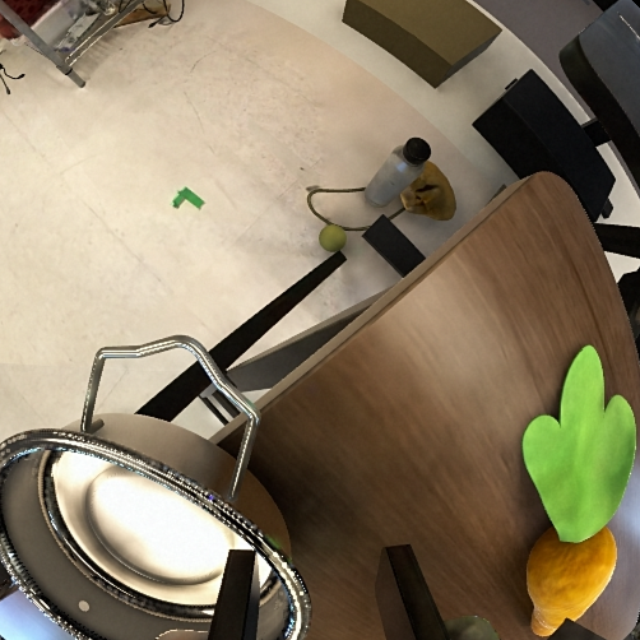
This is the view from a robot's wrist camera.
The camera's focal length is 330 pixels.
Find how much deeper the flask near (x=385, y=186) is than the steel pot near (x=124, y=496) in this image. I need it in mm. Return JSON. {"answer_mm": 573}
camera to point (x=390, y=88) distance pls
I need it in mm. Return JSON. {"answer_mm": 784}
Given point (x=208, y=43) and the carrot plushie near (x=562, y=565), return the one closer to the camera. Return JSON. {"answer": "carrot plushie near (x=562, y=565)"}
Give me the depth of point (x=109, y=228). I need it in mm. Return JSON. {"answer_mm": 729}
